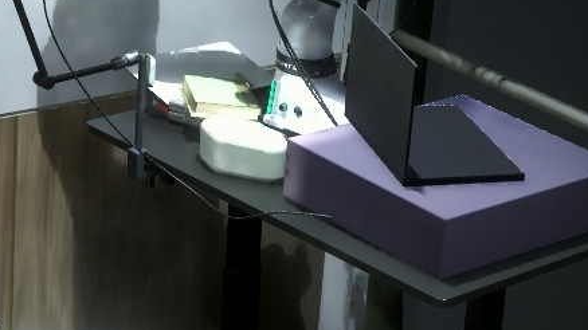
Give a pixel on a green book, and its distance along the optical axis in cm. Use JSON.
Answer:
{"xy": [210, 94], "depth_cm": 415.3}

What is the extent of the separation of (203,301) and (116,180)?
47.1 centimetres

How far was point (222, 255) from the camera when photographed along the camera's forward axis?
4981mm

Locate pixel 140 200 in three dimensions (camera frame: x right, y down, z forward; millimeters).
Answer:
(-366, 85, 4757)

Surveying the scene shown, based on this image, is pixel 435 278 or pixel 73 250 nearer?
pixel 435 278

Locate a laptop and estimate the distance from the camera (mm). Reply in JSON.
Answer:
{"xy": [419, 138], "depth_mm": 3817}

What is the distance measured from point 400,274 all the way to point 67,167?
4.108 ft

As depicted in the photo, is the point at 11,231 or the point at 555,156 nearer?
the point at 555,156

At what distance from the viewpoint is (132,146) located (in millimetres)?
4089

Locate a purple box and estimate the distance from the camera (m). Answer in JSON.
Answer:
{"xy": [552, 209], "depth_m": 3.702}

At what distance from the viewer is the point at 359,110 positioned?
3.849m

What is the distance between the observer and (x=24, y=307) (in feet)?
15.273

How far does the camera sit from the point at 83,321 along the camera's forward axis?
477.9 centimetres

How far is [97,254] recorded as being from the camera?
4733 millimetres

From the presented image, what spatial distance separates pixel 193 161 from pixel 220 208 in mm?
903

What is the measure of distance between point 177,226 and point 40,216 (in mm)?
401

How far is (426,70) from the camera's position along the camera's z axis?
5.224 m

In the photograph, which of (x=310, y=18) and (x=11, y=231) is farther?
(x=11, y=231)

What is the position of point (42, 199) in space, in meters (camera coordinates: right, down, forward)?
(-0.576, 0.078, 4.577)

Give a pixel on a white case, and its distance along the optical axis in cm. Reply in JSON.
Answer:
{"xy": [230, 140], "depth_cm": 393.0}

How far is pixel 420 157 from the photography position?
373.0 cm
